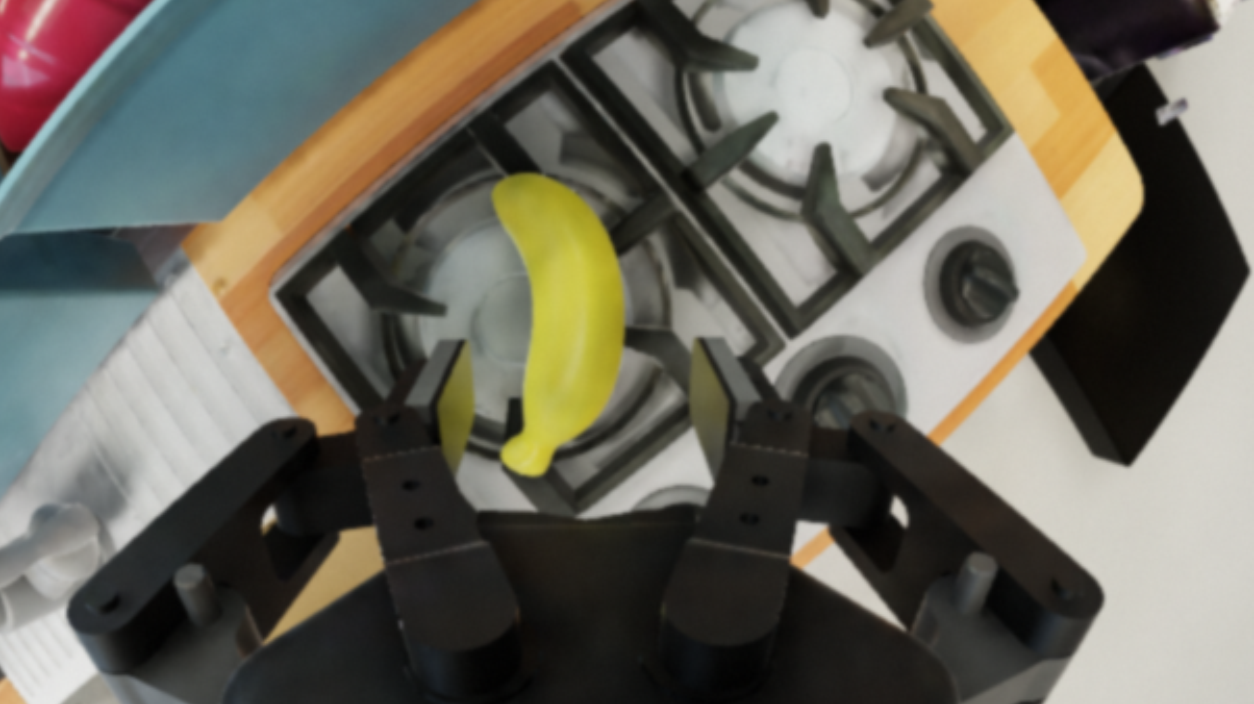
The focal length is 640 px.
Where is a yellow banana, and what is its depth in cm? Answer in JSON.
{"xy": [571, 390], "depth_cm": 18.4}
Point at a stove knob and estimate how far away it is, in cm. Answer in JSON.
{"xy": [965, 280], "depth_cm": 22.0}
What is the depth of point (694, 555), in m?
0.066
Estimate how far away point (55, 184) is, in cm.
10.2
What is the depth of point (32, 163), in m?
0.085
